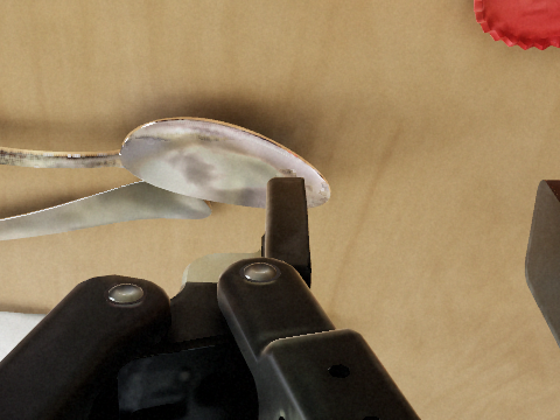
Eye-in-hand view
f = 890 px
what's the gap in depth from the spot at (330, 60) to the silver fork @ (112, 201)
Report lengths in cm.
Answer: 7.7 cm
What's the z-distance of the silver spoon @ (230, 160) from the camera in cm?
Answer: 28.8 cm
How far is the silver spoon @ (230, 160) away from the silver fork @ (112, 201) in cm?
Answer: 5.7 cm
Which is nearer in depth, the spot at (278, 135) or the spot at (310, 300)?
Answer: the spot at (310, 300)
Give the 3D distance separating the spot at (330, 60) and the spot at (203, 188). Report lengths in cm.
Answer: 7.3 cm
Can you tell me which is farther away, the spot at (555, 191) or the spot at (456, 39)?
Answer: the spot at (456, 39)
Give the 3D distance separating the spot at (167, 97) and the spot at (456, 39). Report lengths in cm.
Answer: 8.8 cm
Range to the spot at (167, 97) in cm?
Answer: 26.9 cm
